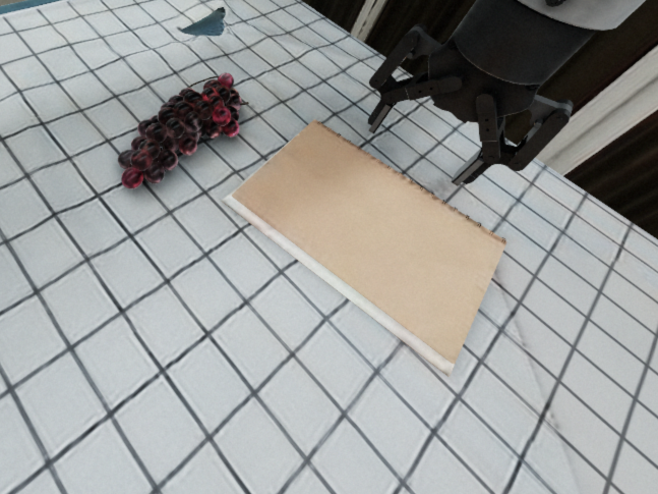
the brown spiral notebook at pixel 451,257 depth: 38 centimetres
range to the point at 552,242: 45 centimetres
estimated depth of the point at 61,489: 19 centimetres
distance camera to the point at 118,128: 31 centimetres
